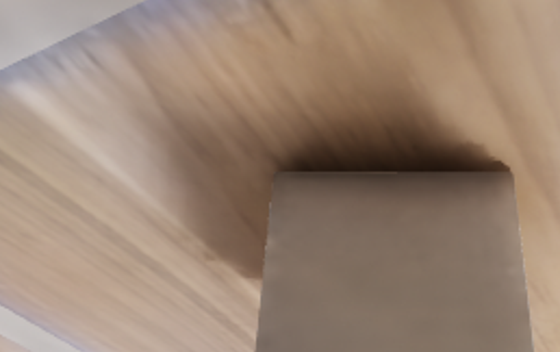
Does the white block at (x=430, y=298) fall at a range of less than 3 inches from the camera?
No.
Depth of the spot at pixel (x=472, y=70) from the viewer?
7.0 inches.
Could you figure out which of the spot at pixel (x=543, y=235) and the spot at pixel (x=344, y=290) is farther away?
The spot at pixel (x=543, y=235).
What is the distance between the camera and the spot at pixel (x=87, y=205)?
9.0 inches.
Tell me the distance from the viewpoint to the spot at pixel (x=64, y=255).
9.9 inches.
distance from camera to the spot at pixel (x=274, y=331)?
7.0 inches.
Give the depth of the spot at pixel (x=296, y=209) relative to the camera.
7.9 inches.
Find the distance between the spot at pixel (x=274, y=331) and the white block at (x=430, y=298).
1.5 inches.
